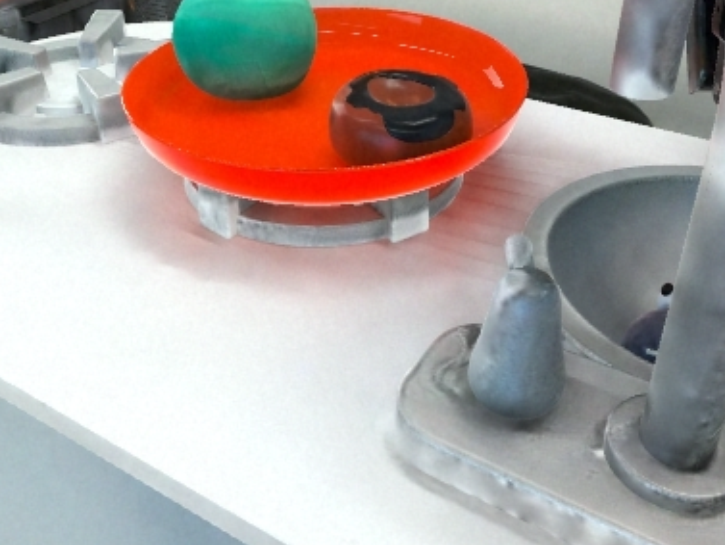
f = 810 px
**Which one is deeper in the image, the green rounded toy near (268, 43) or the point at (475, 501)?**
green rounded toy near (268, 43)

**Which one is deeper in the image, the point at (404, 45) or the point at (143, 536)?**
point at (404, 45)

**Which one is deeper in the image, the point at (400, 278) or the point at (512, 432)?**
point at (400, 278)

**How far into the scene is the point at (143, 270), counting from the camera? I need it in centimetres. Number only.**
32.1

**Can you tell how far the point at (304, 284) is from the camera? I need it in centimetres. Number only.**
31.3

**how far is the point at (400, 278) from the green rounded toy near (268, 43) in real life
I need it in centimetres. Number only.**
12.4

